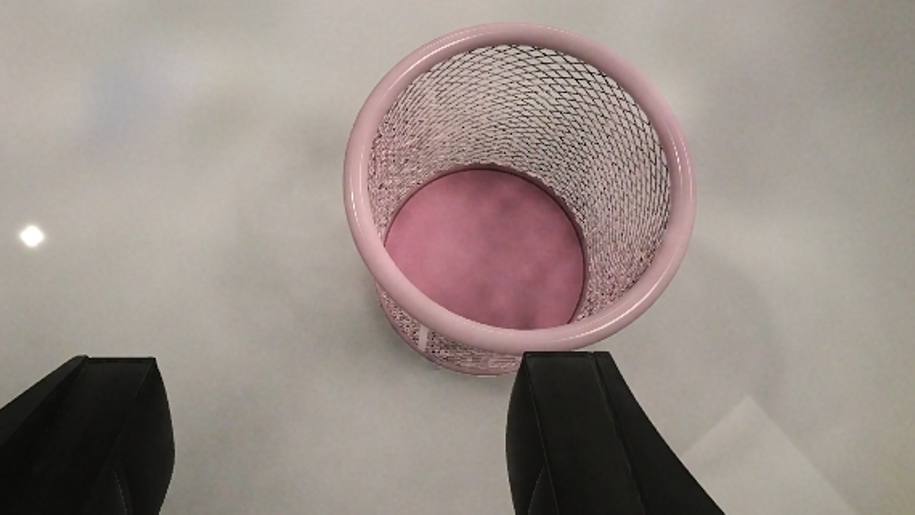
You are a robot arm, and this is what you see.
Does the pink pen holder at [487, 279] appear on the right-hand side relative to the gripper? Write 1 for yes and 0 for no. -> 1
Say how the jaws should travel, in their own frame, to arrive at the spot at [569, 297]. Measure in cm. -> 6.8 centimetres to the right / 6.4 centimetres down / 14.7 centimetres forward
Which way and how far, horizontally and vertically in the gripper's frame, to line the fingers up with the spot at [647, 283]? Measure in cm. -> 6.7 centimetres to the right / 1.4 centimetres down
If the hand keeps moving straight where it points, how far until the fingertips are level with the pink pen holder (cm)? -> around 15.1 centimetres
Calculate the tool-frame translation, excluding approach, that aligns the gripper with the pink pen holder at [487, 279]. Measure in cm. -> 3.9 centimetres to the right / 5.9 centimetres down
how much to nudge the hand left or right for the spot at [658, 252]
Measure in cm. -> 7.1 centimetres to the right
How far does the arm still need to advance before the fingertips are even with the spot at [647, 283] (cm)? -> around 6.6 centimetres
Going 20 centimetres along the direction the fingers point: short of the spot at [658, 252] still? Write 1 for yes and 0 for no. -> 0
